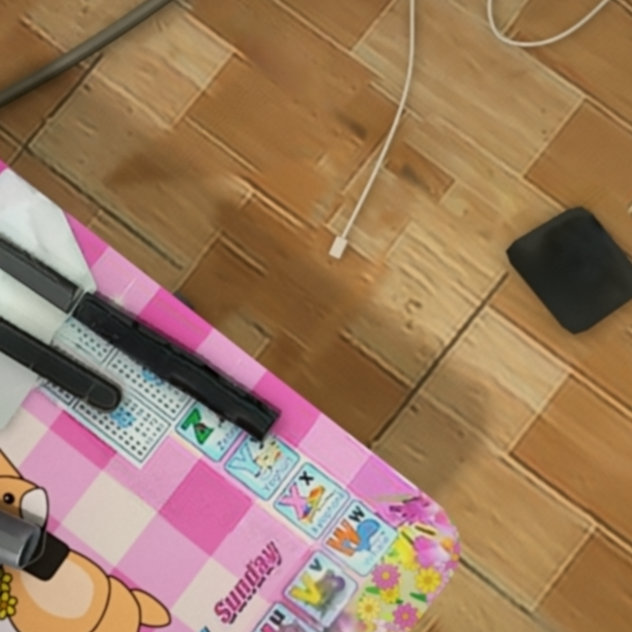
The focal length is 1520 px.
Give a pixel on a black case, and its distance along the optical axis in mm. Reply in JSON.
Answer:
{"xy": [565, 279], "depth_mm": 1224}

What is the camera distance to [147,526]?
0.905 meters

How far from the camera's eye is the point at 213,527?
0.900 metres

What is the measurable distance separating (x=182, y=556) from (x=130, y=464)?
63 mm

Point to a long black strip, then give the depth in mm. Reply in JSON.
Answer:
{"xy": [3, 340], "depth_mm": 923}

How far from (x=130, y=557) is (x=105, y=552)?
0.015 m

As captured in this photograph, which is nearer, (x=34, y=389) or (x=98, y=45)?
(x=34, y=389)

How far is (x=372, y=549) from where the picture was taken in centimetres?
88.9

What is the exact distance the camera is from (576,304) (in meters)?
1.221

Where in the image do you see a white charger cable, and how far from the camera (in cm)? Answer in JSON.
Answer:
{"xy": [340, 243], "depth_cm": 125.2}

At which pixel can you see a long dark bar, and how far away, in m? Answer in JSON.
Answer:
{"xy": [91, 307], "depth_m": 0.914}

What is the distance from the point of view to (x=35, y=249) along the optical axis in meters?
0.934

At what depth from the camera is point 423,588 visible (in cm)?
88.3

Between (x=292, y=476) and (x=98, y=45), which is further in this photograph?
(x=98, y=45)

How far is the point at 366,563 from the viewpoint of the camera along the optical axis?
0.888 m

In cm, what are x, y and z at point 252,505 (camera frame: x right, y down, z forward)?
(-3.7, 11.2, 90.0)

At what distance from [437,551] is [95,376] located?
0.228 metres

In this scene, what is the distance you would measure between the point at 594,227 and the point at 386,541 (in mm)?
437

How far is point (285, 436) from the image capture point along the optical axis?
2.967ft

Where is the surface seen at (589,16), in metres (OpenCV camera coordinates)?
(0.227, -0.249, 1.262)
